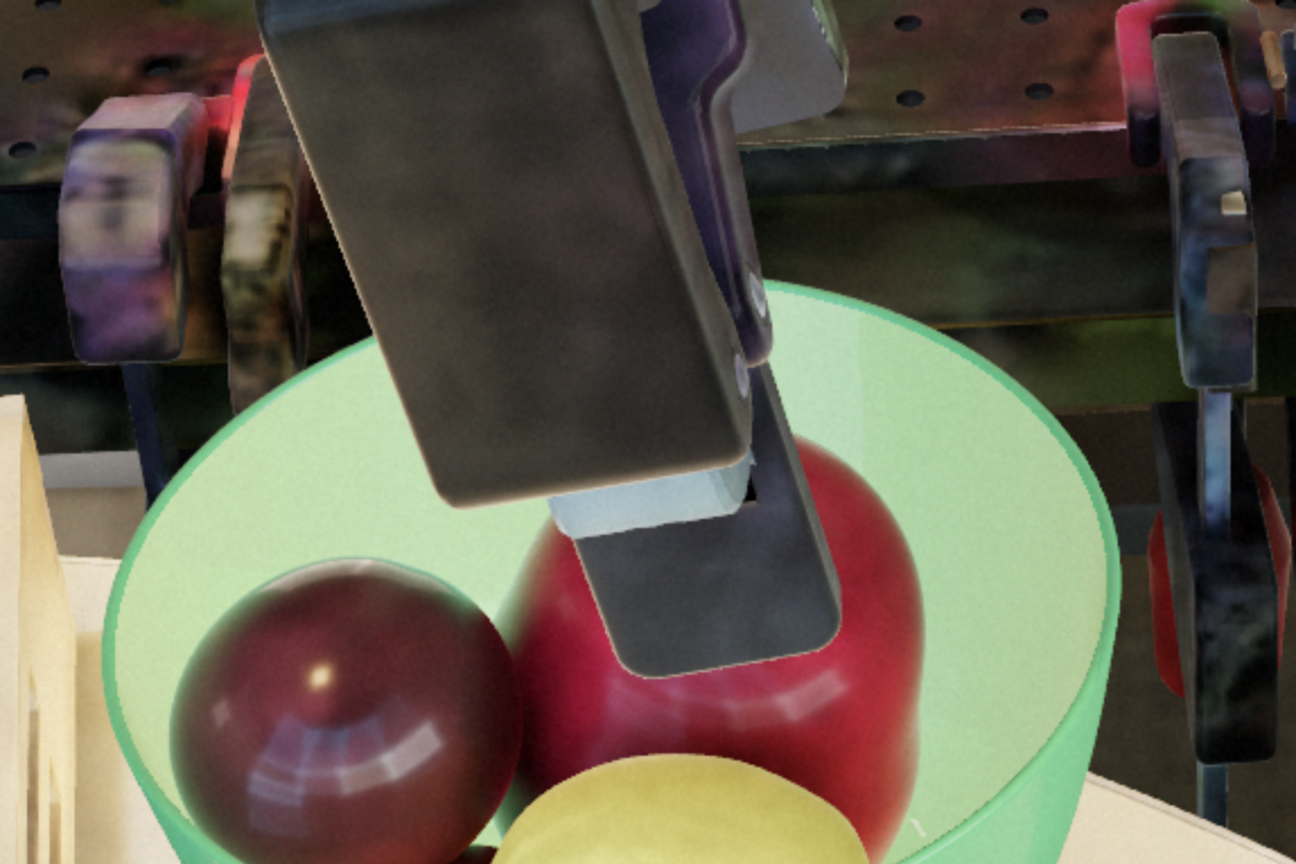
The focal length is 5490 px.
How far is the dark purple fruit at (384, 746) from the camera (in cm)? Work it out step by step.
Physical size ≈ 5.2 cm
Edges: (207, 629), (491, 818)
Size in pixels = √((491 − 207)² + (818 − 629)²) = 341 px
Distance = focal length × physical size ÷ size in pixels = 5490 × 5.2 ÷ 341 = 83.7 cm
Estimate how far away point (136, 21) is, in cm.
113.1
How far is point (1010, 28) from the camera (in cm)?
110.1
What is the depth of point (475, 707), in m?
0.819
